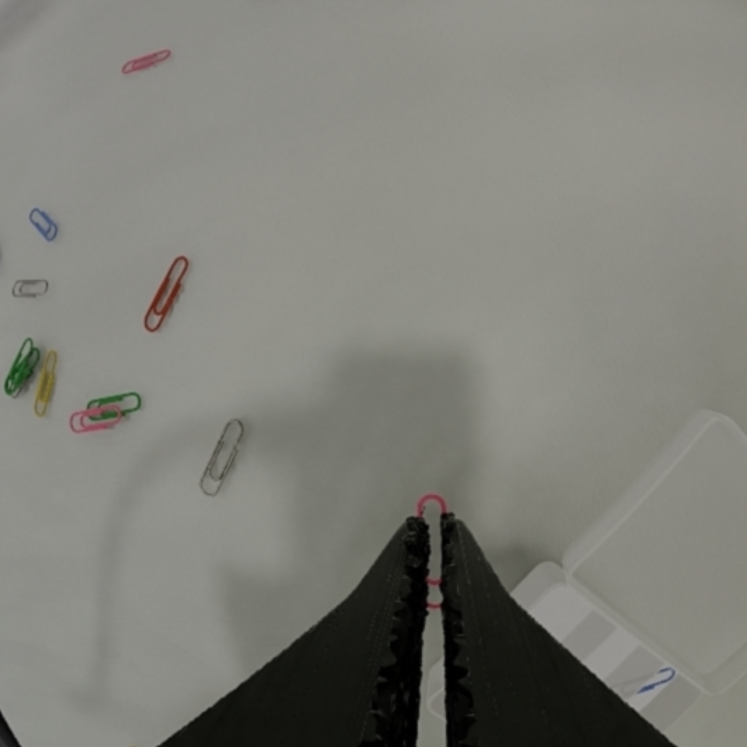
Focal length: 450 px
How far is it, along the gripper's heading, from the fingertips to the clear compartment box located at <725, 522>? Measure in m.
About 0.009 m.
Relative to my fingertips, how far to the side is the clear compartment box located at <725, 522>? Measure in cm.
8.5 cm right.
